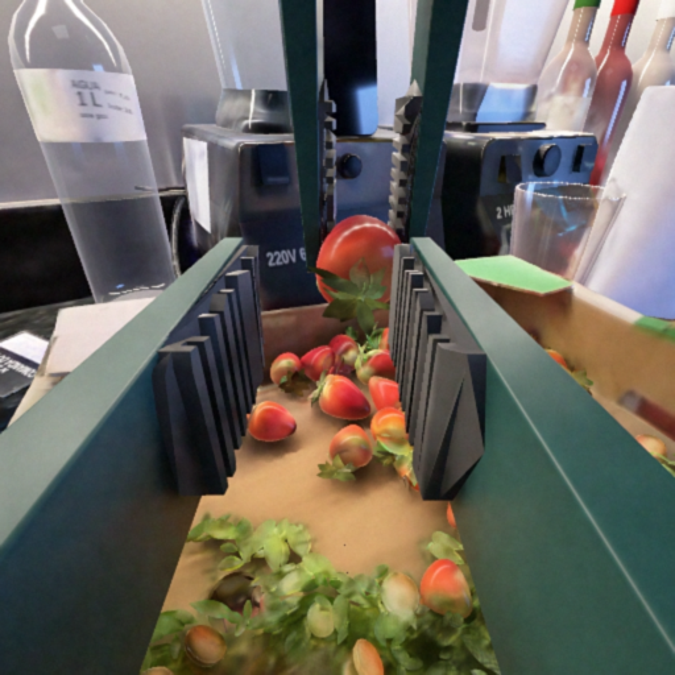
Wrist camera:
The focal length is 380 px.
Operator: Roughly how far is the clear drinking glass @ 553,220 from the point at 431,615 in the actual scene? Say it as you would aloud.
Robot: Two hundred seventy-three millimetres.
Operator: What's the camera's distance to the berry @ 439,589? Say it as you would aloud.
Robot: One hundred forty millimetres.
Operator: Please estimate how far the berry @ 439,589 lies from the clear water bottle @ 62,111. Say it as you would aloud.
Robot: Three hundred eighty-nine millimetres.
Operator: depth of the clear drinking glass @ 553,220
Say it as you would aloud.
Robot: Two hundred eighty-seven millimetres.
